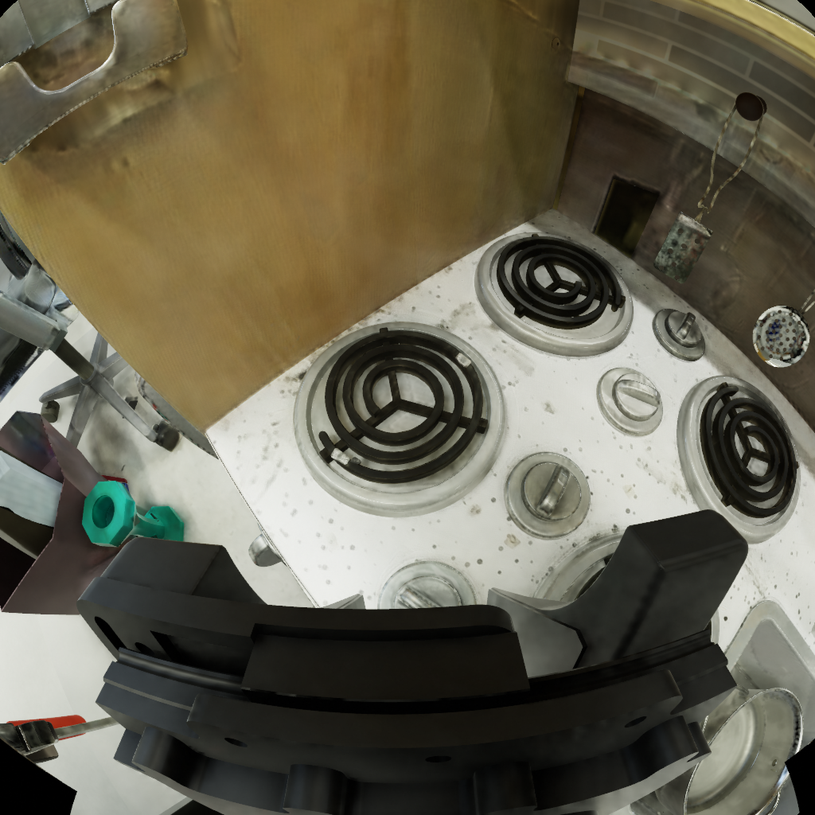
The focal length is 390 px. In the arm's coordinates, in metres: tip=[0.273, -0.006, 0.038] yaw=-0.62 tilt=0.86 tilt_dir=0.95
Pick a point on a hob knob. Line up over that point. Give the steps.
Hob knob: at (553, 489)
Going straight down, the gripper lands at: (425, 599)
Offset right in the picture ≈ 0.072 m
Offset up in the picture ≈ 0.052 m
Picture right, in the arm's axes = (cos(yaw), sin(yaw)) = (cos(-0.62), sin(-0.62)) = (0.814, -0.581)
Picture up, in the arm's axes = (-sin(yaw), cos(yaw)) = (0.581, 0.814)
Move = offset right × picture right + offset up × picture up = 0.072 × (0.814, -0.581) + 0.052 × (0.581, 0.814) = (0.089, 0.000) m
Target = tip + move = (0.273, -0.006) + (0.089, 0.000) = (0.362, -0.006) m
Length of the move = √(0.089² + 0.000²) = 0.089 m
Already lined up (within 0.02 m)? 0.089 ≥ 0.02, so no
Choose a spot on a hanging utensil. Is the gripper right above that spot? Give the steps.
Hanging utensil: at (804, 341)
Going straight down, the gripper lands at: (425, 599)
Offset right in the picture ≈ 0.271 m
Offset up in the picture ≈ 0.110 m
Picture right, in the arm's axes = (cos(yaw), sin(yaw)) = (cos(-0.62), sin(-0.62)) = (0.814, -0.581)
Picture up, in the arm's axes = (-sin(yaw), cos(yaw)) = (0.581, 0.814)
Move = offset right × picture right + offset up × picture up = 0.271 × (0.814, -0.581) + 0.110 × (0.581, 0.814) = (0.285, -0.068) m
Target = tip + move = (0.273, -0.006) + (0.285, -0.068) = (0.558, -0.074) m
Length of the move = √(0.285² + (-0.068)²) = 0.293 m
Lined up (within 0.02 m)? 0.293 ≥ 0.02, so no
